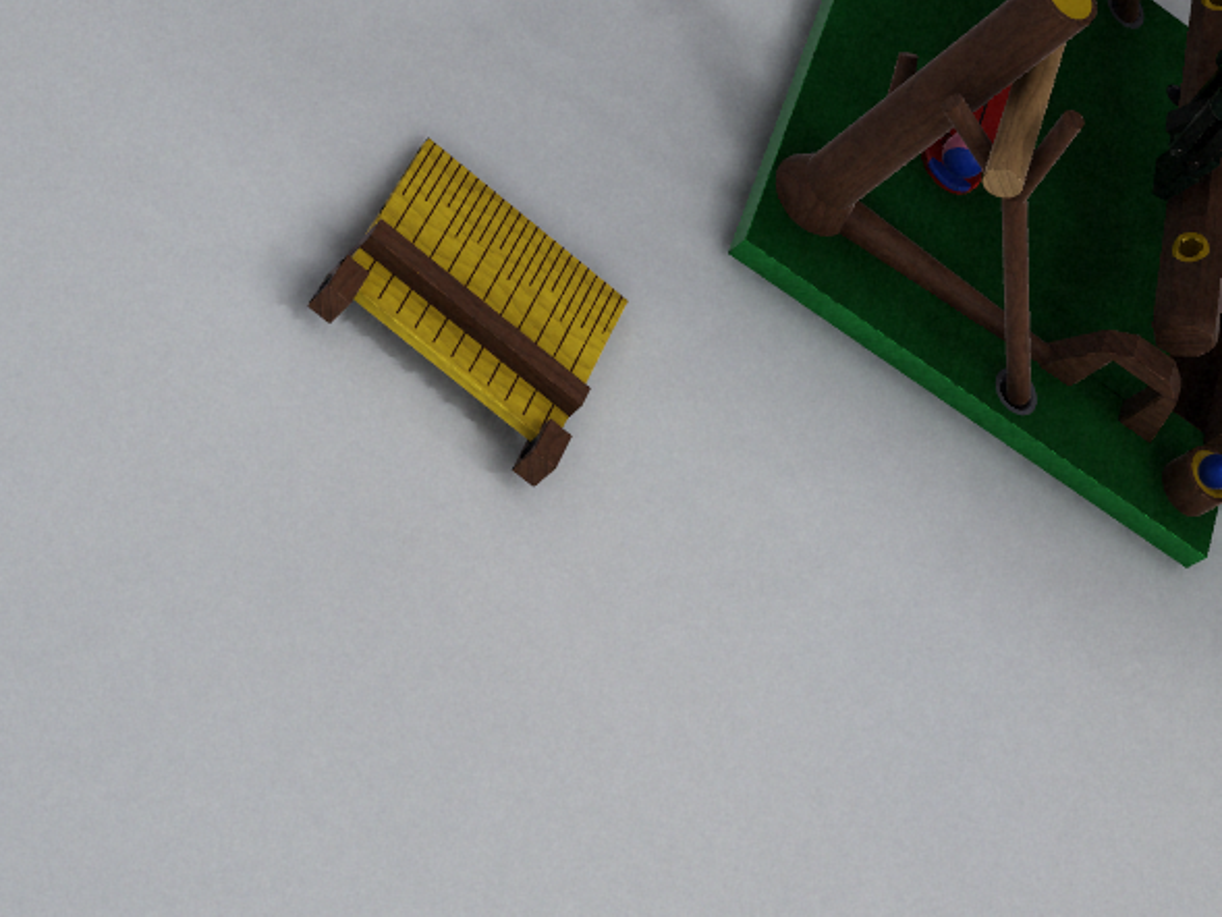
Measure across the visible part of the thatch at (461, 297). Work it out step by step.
Actual size ≈ 9.6 cm
Edges: (371, 224), (586, 397)
Apparent size = √((586 - 371)² + (397 - 224)²) = 276 px
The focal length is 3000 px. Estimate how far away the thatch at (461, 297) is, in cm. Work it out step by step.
Depth = focal length · actual size / apparent size = 3000 · 9.6 / 276 = 104.3 cm
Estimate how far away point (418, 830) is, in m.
0.960
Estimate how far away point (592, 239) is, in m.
1.098
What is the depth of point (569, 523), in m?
1.040
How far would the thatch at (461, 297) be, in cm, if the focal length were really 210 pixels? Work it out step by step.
Depth = focal length · actual size / apparent size = 210 · 9.6 / 276 = 7.3 cm
